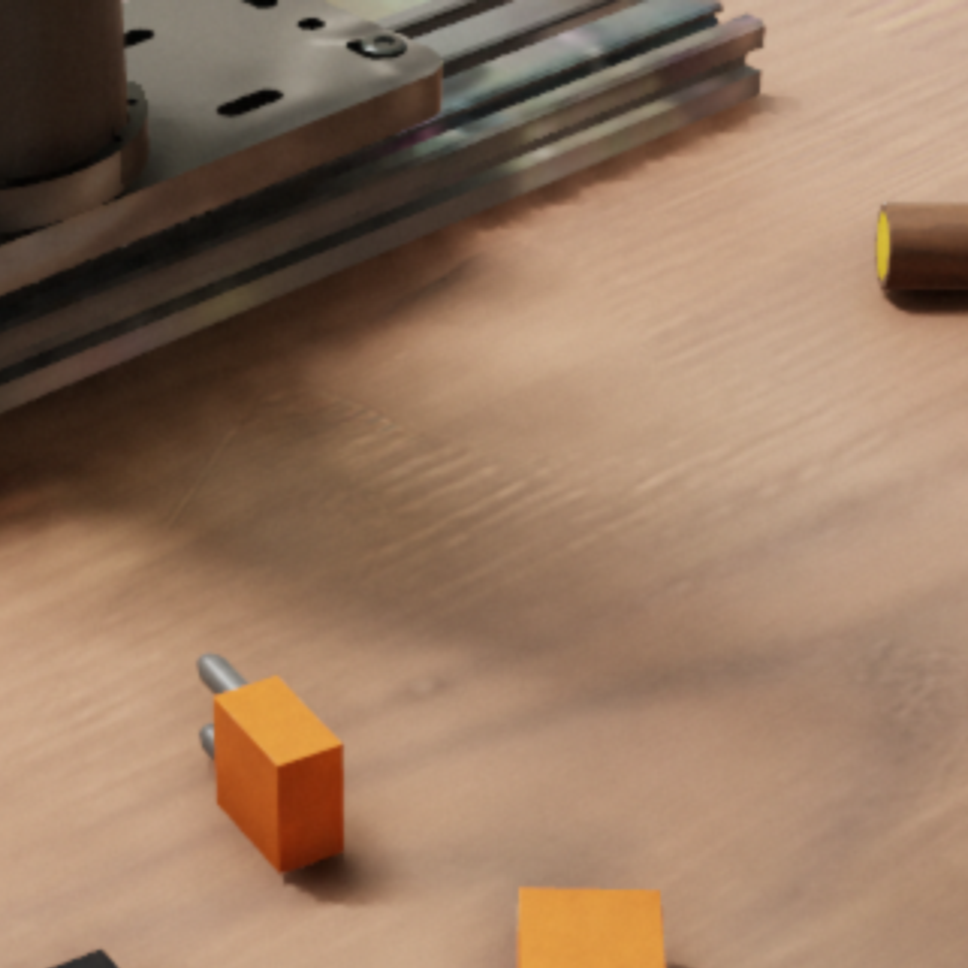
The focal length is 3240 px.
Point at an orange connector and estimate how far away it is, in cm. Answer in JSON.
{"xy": [278, 764], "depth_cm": 50.8}
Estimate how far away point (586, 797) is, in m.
0.54
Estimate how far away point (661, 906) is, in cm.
51.8
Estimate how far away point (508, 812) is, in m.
0.54
